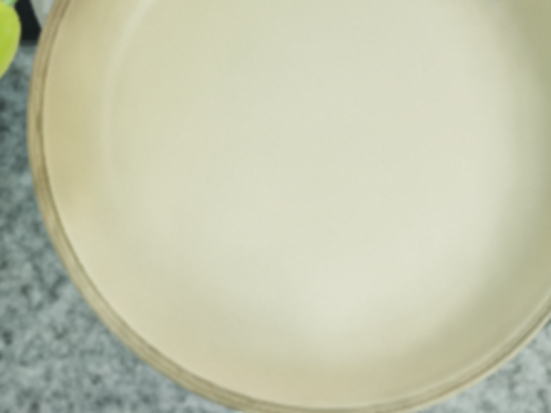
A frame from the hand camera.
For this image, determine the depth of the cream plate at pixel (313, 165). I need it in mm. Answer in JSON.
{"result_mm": 361}
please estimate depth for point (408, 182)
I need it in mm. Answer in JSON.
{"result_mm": 366}
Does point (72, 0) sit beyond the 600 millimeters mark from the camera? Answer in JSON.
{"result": false}
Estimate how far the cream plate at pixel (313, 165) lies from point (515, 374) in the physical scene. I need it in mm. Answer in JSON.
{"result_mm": 455}
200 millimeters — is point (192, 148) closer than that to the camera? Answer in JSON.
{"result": false}
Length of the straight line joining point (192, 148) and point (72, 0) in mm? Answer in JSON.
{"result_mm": 67}
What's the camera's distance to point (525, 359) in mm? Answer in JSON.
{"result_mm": 769}
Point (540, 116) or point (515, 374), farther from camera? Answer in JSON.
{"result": "point (515, 374)"}
